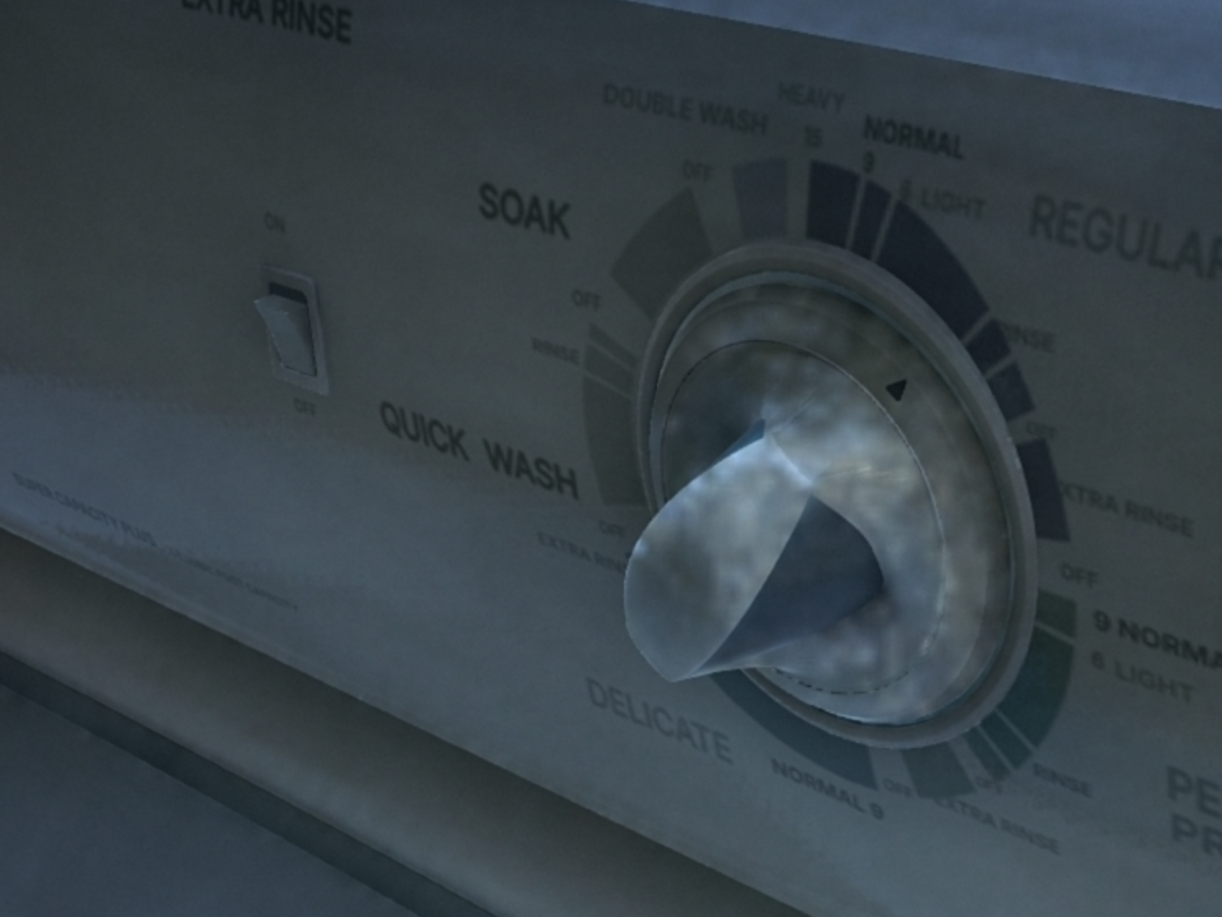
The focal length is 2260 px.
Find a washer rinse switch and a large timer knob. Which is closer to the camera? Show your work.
Washer rinse switch: at (276, 308), depth ≈ 37.8 cm
Large timer knob: at (789, 423), depth ≈ 28.8 cm
Compare the depths: 28.8 < 37.8
Closer to the camera: large timer knob
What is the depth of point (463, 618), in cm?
39.0
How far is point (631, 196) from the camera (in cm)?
32.2
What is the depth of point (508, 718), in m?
0.399
